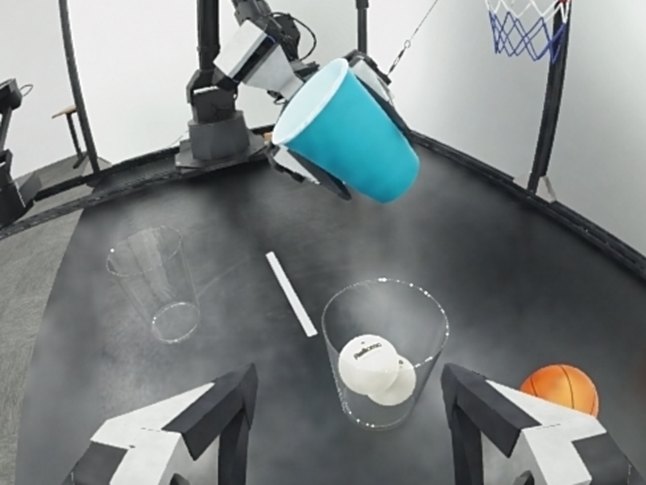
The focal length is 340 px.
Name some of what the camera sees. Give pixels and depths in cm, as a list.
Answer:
- blue cup (360, 134): 25.5 cm
- clear glass (157, 283): 26.2 cm

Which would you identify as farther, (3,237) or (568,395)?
(3,237)

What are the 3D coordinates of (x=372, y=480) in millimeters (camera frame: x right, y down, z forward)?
(32, 163, 194)

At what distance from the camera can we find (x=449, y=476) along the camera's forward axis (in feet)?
0.62

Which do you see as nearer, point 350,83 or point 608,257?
point 350,83

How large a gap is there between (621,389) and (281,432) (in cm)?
30.3

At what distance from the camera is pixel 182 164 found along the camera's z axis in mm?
651

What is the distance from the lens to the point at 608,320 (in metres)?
0.28

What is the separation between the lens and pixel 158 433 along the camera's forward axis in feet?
0.23

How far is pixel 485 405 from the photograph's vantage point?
0.293 ft

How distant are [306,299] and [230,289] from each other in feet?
0.29

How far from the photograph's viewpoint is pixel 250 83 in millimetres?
330

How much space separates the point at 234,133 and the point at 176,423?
645 mm

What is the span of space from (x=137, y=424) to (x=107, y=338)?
1.014 feet

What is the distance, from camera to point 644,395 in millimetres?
194

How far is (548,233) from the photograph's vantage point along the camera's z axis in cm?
41.8

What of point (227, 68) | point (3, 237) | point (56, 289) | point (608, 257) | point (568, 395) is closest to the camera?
point (568, 395)

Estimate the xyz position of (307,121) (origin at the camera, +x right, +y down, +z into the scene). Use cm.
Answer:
(-1.1, -8.6, 23.4)
